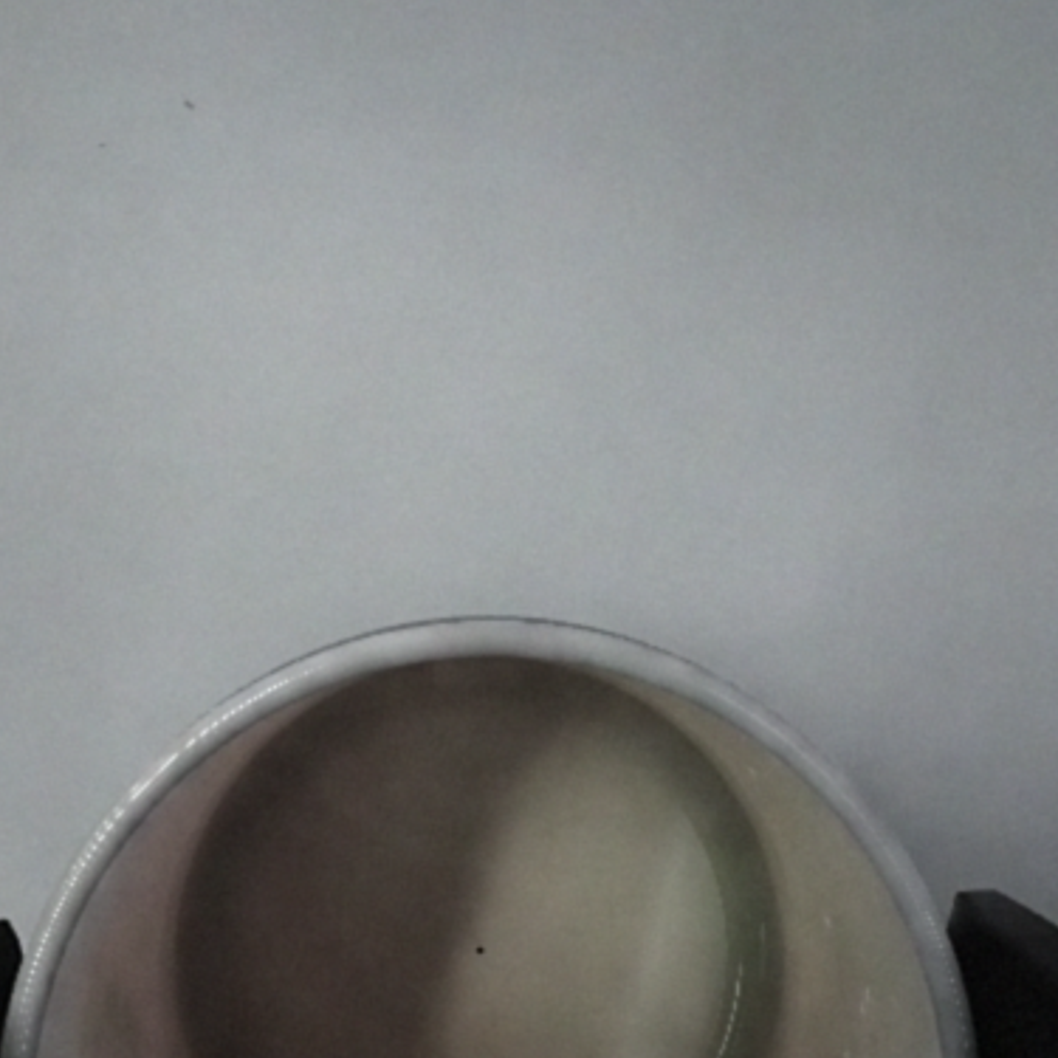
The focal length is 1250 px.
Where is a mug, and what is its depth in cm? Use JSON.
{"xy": [455, 907], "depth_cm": 18.6}
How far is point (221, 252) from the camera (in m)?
0.244
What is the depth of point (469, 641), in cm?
10.4
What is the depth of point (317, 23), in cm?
24.7
